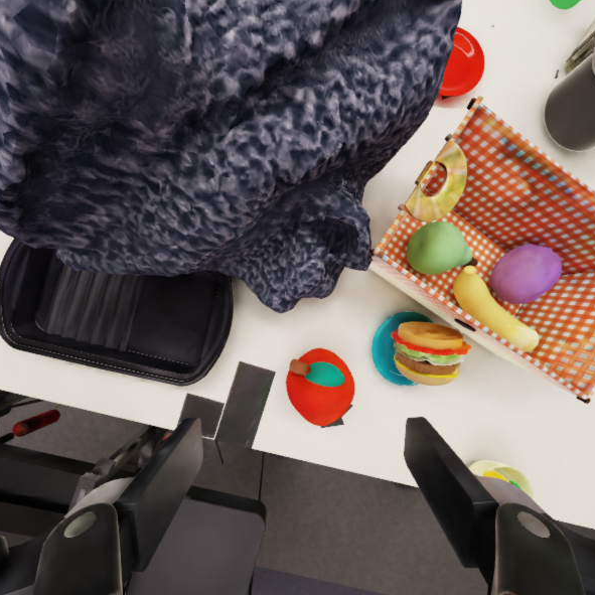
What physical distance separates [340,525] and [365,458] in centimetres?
118.2

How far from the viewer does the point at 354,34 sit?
0.142 m

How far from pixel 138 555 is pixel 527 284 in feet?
1.254

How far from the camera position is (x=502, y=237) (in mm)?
306

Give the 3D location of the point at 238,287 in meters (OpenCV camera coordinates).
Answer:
(-0.078, -0.011, 0.298)

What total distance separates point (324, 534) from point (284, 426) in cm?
125.2

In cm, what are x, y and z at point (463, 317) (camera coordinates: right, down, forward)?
(15.8, 2.1, 21.3)

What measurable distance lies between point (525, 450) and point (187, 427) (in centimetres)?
47.0

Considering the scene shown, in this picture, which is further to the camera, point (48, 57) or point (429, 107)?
point (429, 107)

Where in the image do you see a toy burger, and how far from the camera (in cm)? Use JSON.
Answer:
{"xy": [429, 344], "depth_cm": 23.5}

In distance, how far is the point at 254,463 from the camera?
41.17 inches

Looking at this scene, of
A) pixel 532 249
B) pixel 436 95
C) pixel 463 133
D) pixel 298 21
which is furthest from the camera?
pixel 532 249

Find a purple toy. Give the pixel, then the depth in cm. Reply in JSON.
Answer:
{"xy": [521, 283], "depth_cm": 26.5}

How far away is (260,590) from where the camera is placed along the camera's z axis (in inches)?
40.45

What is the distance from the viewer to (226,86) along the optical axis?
12.5 centimetres

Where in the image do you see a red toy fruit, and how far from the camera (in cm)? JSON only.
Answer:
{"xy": [314, 397], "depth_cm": 22.7}

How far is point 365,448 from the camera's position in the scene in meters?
0.301

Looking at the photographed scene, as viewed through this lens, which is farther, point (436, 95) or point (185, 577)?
point (185, 577)

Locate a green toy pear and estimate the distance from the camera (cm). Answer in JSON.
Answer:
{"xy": [441, 237], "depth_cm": 25.2}

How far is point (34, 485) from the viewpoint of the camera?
0.256 m

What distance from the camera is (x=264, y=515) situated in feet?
0.900
